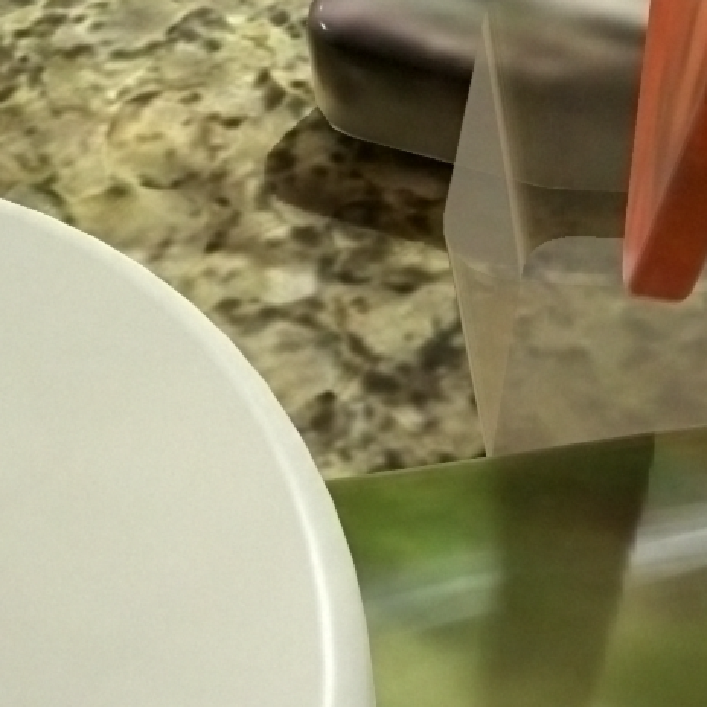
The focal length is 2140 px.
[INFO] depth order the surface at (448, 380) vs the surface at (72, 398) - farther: the surface at (448, 380)
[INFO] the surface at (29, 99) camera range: 0.49 meters
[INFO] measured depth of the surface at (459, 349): 0.42 meters
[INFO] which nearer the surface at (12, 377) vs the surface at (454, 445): the surface at (12, 377)
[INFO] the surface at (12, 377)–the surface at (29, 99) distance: 0.31 meters
